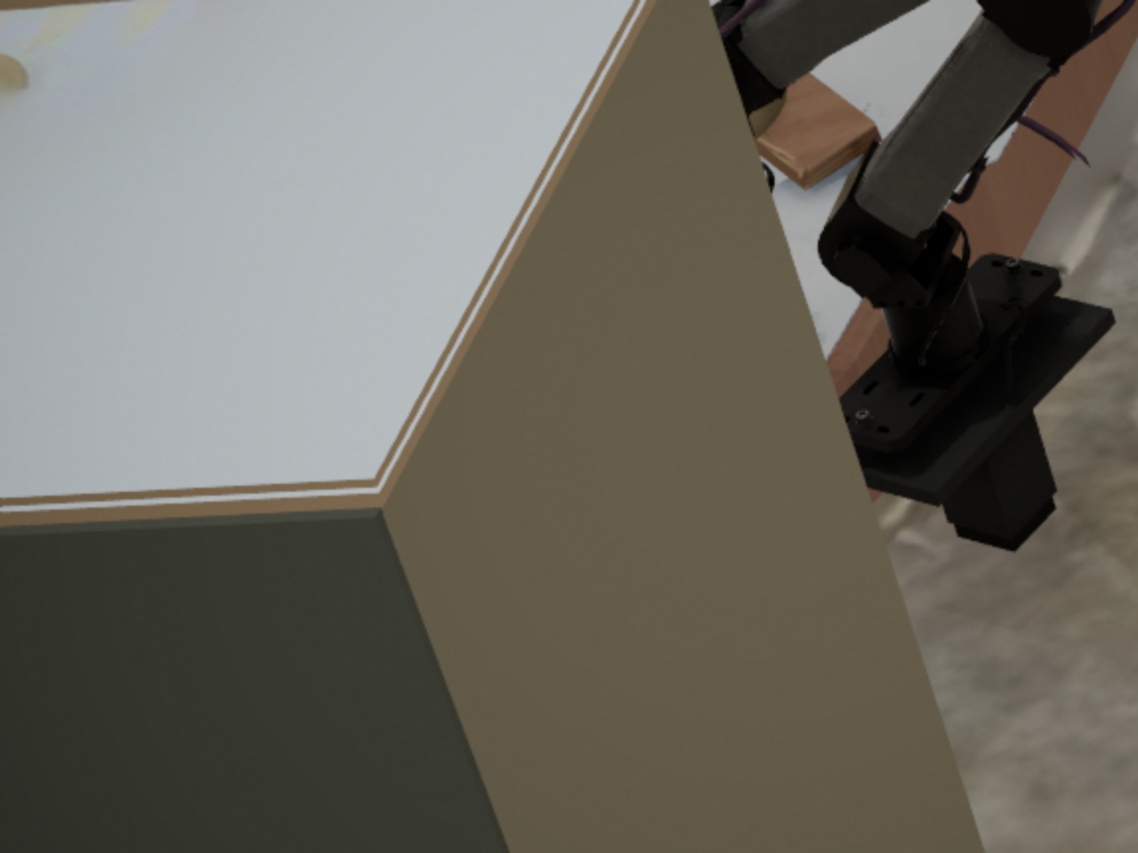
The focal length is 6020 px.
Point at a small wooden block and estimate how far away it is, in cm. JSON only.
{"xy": [812, 137], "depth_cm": 437.2}
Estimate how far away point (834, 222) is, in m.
4.005
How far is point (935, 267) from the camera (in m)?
4.038
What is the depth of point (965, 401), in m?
4.087
